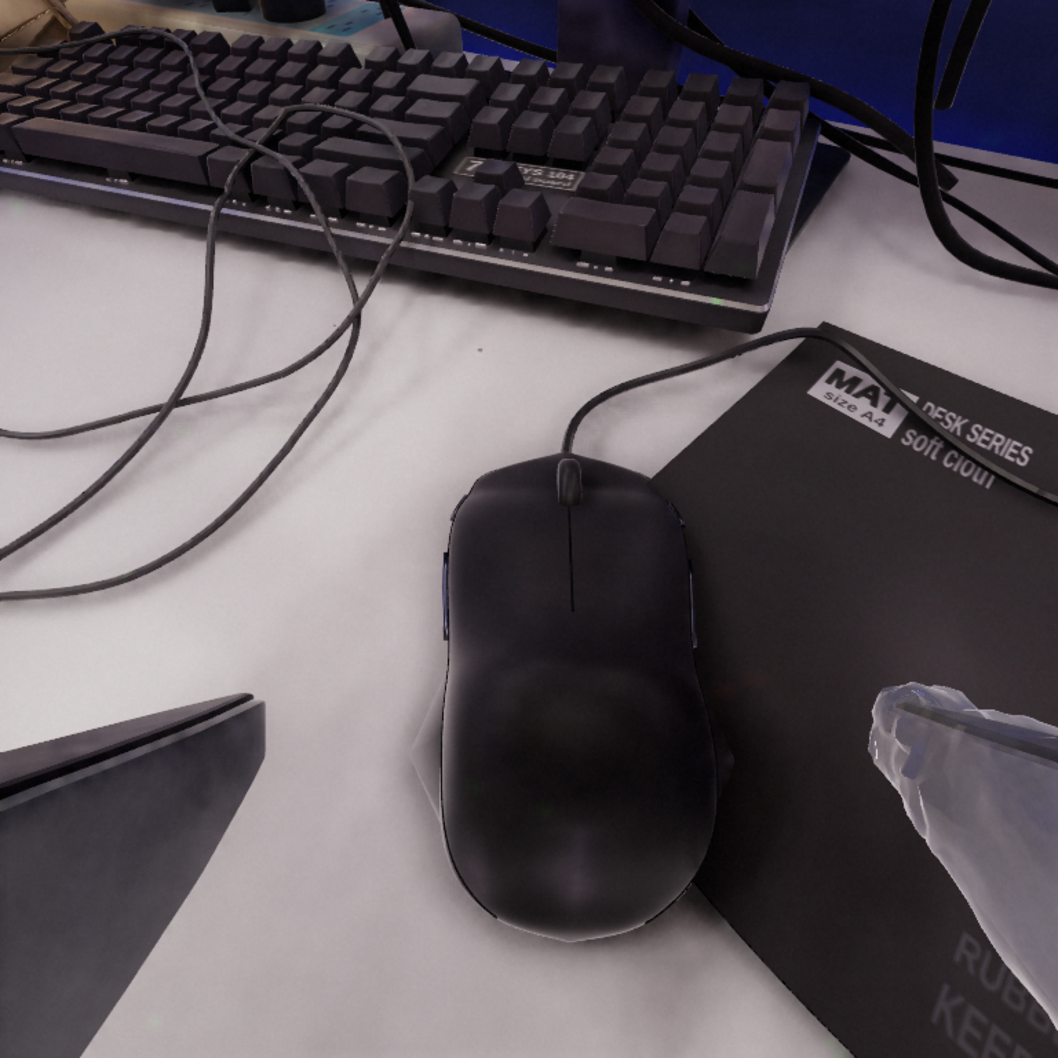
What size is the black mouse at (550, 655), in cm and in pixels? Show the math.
True size ~ 11.1 cm
Opposite edges: (511, 465), (608, 935)
Apparent size = sqrt((608 - 511)**2 + (935 - 465)**2) = 480 px
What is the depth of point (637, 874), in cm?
10.2
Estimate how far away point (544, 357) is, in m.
0.217
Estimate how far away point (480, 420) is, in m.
0.199
